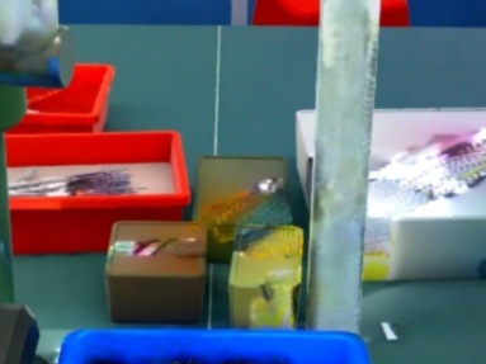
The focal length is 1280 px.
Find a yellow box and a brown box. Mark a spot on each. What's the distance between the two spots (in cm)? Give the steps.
Yellow box: at (267, 258), depth: about 97.2 cm
Brown box: at (164, 284), depth: about 96.7 cm
Offset in the image plane: about 8.0 cm
Depth offset = 97.2 - 96.7 = 0.5 cm
Straight-line distance = sqrt(offset in the image plane^2 + depth offset^2) = sqrt(8.0^2 + 0.5^2) = 8.0 cm
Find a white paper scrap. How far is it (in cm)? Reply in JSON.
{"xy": [394, 329], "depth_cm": 97.6}
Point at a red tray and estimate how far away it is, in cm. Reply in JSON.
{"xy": [56, 213], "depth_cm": 106.8}
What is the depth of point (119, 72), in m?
1.49
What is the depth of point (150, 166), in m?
1.18
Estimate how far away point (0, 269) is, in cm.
81.3
